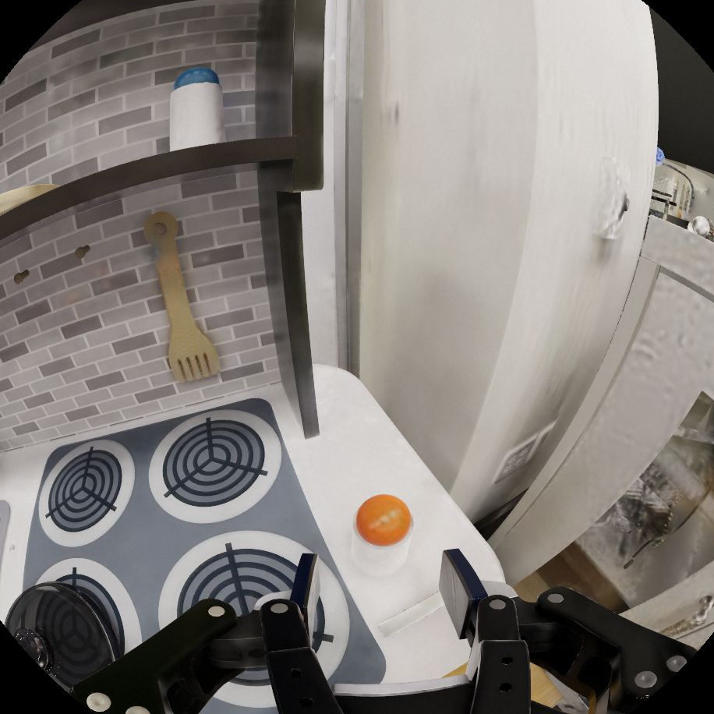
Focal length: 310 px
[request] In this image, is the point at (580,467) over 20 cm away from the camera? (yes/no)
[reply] yes
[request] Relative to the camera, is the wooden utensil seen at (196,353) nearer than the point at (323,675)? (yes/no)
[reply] no
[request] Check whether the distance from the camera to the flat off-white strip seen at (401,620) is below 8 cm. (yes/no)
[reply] no
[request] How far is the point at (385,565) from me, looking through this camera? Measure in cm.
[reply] 14.0
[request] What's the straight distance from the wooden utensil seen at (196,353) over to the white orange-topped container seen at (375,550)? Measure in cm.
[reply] 21.0
